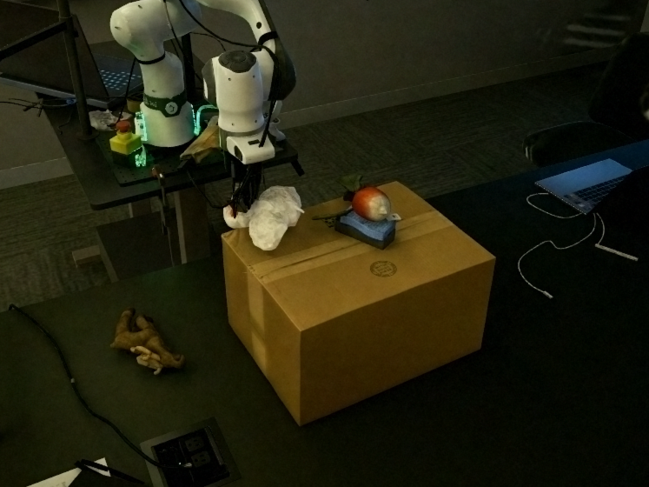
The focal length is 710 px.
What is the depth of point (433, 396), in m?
1.499
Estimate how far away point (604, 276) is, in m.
1.832
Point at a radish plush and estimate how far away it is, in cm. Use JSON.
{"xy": [377, 207], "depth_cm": 143.6}
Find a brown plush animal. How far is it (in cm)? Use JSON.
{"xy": [148, 343], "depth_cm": 156.4}
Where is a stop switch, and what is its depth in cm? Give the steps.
Location: (128, 140)
Endpoints: (122, 120), (130, 168)
Size in the image = √((130 - 122)² + (168 - 120)²) = 49 px
Real size ≈ 12.9 cm
Depth = focal length × real size / size in the image = 710 × 12.9 / 49 = 186.9 cm
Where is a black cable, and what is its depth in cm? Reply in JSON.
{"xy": [82, 400], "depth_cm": 146.4}
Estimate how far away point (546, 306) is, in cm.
173.7
